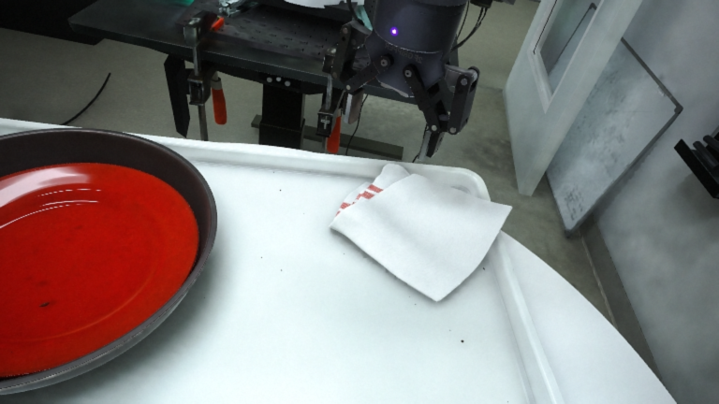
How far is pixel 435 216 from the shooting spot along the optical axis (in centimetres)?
55.1

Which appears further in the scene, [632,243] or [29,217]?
[632,243]

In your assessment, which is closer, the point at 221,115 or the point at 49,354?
the point at 49,354

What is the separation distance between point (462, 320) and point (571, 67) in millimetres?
1424

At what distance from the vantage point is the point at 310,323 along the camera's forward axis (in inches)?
17.89

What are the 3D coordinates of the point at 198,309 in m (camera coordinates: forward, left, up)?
(0.445, 0.158, -0.105)

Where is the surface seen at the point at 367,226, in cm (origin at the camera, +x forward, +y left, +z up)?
(51.8, -0.9, -2.8)

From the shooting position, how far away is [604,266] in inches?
61.31

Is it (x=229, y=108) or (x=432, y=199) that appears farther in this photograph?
(x=229, y=108)

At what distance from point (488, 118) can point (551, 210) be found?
65.5 cm

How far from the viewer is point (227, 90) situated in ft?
6.79

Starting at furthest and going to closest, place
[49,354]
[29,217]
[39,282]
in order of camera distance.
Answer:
[29,217] > [39,282] > [49,354]

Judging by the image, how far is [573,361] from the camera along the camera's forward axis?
47.6 cm

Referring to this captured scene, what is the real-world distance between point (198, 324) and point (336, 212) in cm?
21.5

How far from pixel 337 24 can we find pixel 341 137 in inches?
41.95

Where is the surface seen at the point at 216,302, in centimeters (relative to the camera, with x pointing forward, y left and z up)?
(45.4, 14.2, -10.0)

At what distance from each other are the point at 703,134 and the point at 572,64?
1.683ft

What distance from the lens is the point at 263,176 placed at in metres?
0.60

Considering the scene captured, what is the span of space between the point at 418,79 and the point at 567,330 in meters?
0.32

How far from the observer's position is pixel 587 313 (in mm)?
526

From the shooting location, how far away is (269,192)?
22.91 inches

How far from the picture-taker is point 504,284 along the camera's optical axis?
1.685 feet

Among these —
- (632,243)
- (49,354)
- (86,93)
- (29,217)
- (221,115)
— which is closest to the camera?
(49,354)
